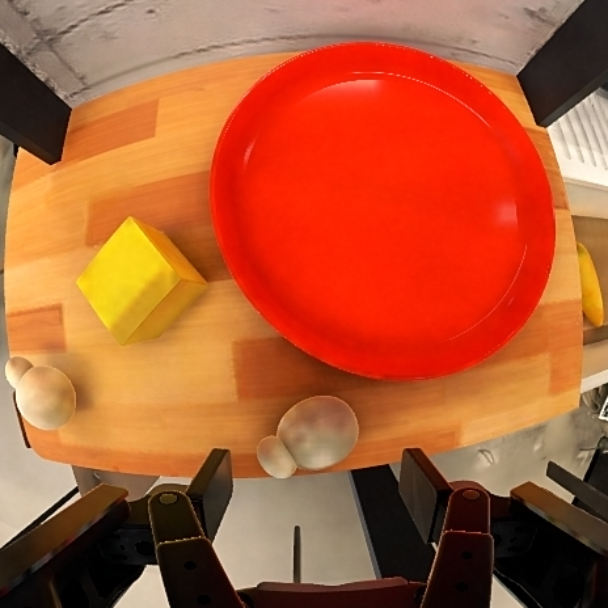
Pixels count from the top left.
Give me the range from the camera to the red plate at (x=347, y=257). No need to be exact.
15 cm
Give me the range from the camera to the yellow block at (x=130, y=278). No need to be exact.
11 cm
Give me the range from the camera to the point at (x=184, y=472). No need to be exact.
15 cm
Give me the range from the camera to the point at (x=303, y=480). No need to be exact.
69 cm
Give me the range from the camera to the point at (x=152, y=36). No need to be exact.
11 cm
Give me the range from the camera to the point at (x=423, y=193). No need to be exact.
15 cm
